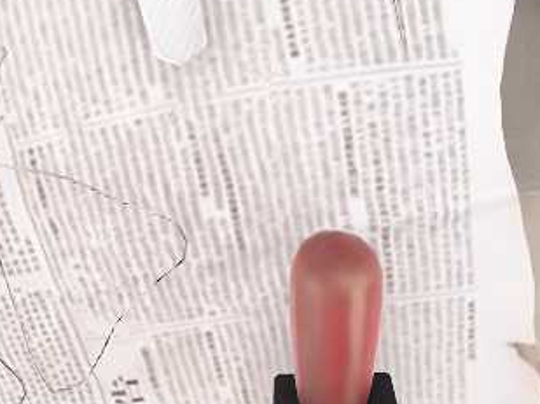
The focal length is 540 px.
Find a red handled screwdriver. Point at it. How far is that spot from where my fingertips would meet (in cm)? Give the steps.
Where the fingertips would meet: at (332, 398), depth ~ 16.7 cm
Red handled screwdriver: at (339, 340), depth ~ 13.4 cm
Ahead = object depth - fingertip depth = 13.4 - 16.7 = -3.3 cm
Right of the fingertips ~ 0.1 cm
Down from the fingertips ~ -2.2 cm
Total distance = sqrt(ahead**2 + right**2 + down**2) = sqrt((-3.3)**2 + 0.1**2 + (-2.2)**2) = 4.0 cm
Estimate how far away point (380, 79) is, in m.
0.137
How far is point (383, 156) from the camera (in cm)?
14.8
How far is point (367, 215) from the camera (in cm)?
15.7
